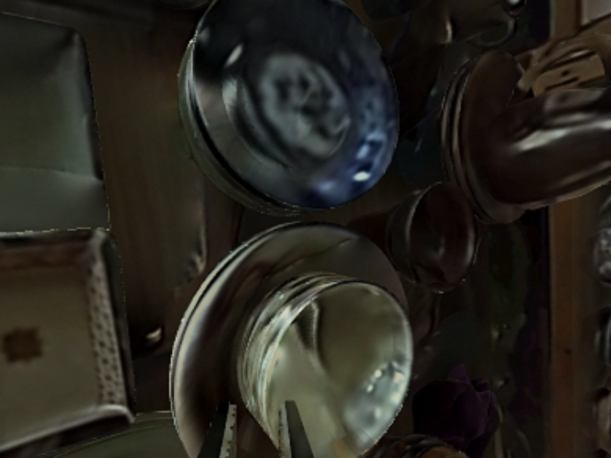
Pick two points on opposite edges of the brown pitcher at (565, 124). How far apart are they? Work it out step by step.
Actual size ≈ 12.5 cm
Edge pixels: (545, 55), (585, 194)
Size in the image = sqrt((585 - 545)^2 + (194 - 55)^2) = 145 px
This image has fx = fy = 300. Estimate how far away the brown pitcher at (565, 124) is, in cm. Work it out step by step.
Distance from the camera = focal length * actual size / size in the image = 300 * 12.5 / 145 = 25.9 cm
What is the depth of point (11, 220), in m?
0.16
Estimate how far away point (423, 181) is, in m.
0.34
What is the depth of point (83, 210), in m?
0.17
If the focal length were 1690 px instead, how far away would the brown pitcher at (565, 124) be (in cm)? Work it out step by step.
Distance from the camera = focal length * actual size / size in the image = 1690 * 12.5 / 145 = 145.7 cm
